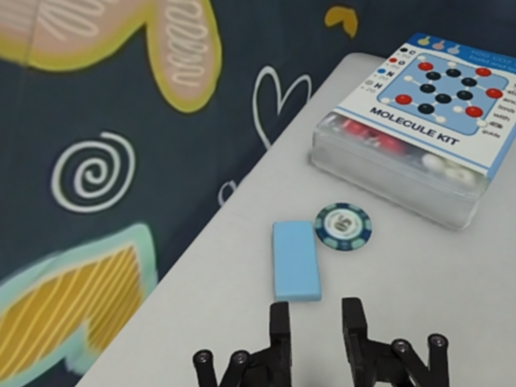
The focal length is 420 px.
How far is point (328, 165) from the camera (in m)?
0.334
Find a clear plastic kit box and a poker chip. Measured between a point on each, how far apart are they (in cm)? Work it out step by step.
Clear plastic kit box: at (348, 165), depth ≈ 32.0 cm
Poker chip: at (334, 223), depth ≈ 29.9 cm
Gap in the image plane ≈ 4.4 cm
Depth gap = 32.0 − 29.9 = 2.1 cm
Distance = √(gap in the image plane² + depth gap²) = √(4.4² + 2.1²) = 4.9 cm
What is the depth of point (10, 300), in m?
0.199
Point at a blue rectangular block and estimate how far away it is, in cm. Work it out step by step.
Pixel: (296, 244)
Edges: (273, 262), (317, 260)
Size in the image = √((317 − 273)² + (262 − 260)²) = 44 px
Real size ≈ 2.9 cm
Distance from the camera = focal length × real size ÷ size in the image = 420 × 2.9 ÷ 44 = 27.7 cm
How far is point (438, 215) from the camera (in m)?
0.297
